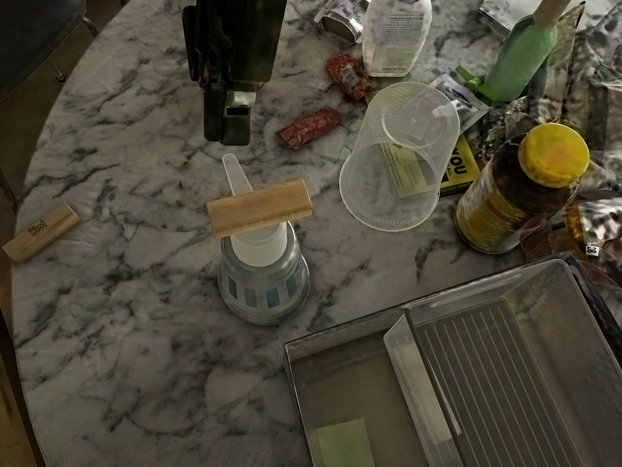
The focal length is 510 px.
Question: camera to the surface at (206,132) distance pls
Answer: approx. 15.2 inches

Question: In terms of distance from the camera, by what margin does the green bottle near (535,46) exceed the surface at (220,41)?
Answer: approx. 8.4 inches

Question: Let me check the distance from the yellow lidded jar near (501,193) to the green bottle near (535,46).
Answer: approx. 7.9 inches

